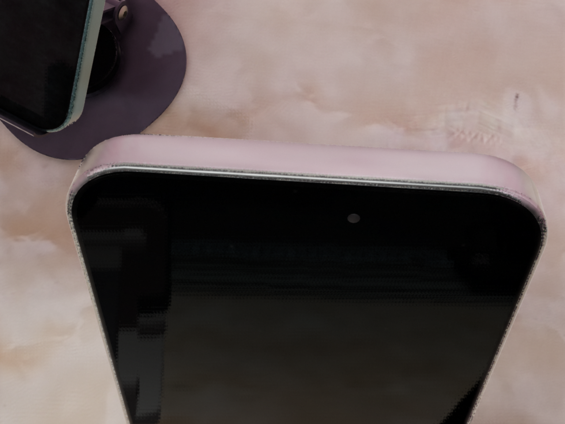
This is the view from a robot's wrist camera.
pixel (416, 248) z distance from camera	10.0 cm
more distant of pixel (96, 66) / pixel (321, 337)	pixel (96, 66)
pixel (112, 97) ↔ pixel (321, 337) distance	19.6 cm
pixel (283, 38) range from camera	29.0 cm
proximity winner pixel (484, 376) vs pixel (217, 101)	pixel (484, 376)
